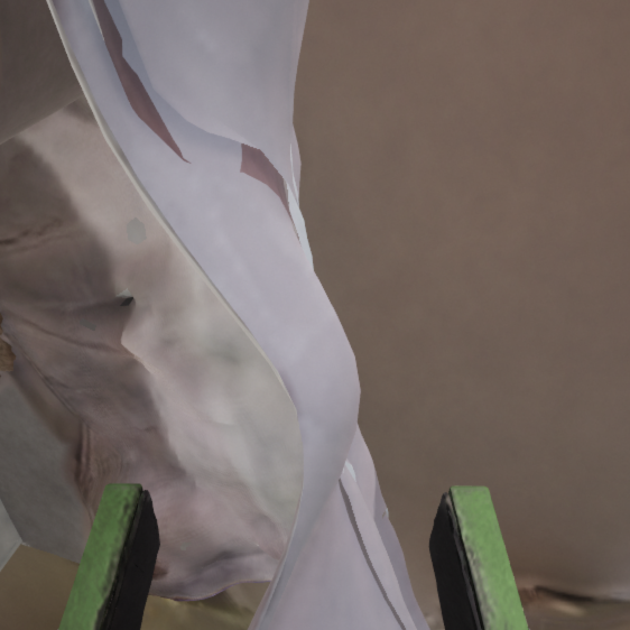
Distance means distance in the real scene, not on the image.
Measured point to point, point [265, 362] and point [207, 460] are 14 cm apart.
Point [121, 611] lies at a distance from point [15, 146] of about 47 cm.
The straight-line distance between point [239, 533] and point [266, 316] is 57 cm.
